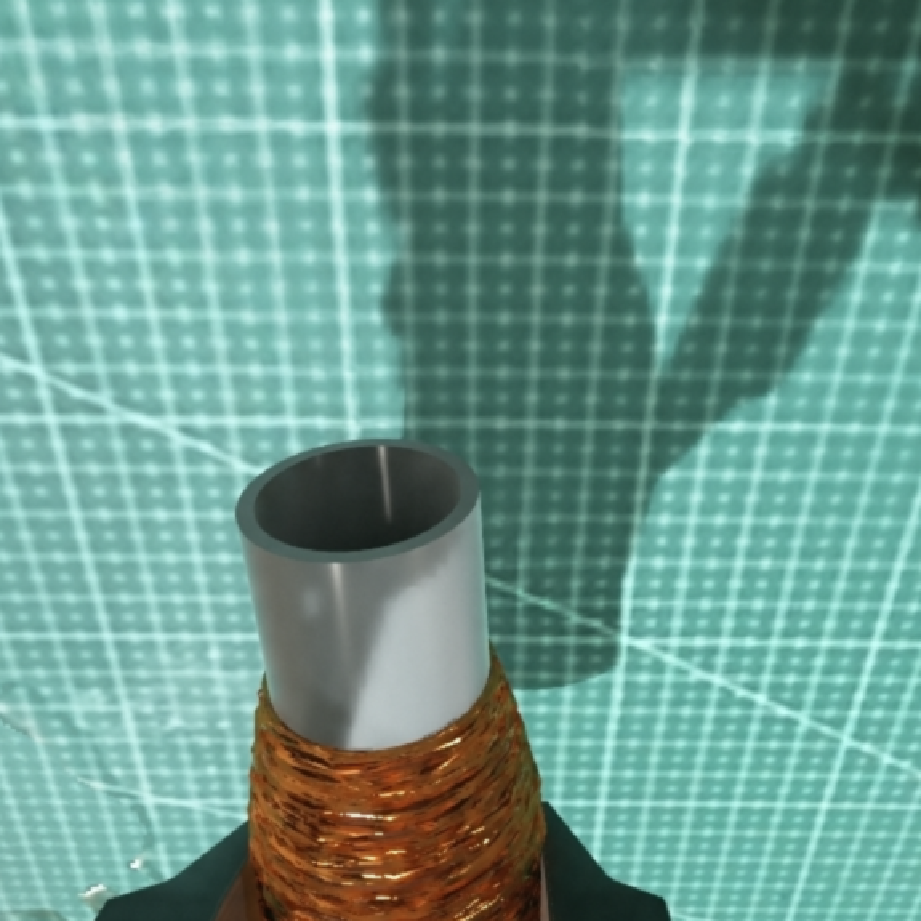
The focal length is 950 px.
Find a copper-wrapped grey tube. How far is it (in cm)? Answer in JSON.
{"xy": [377, 646], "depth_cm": 9.1}
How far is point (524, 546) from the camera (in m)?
0.172
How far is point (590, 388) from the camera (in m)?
0.155
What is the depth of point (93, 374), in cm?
15.3
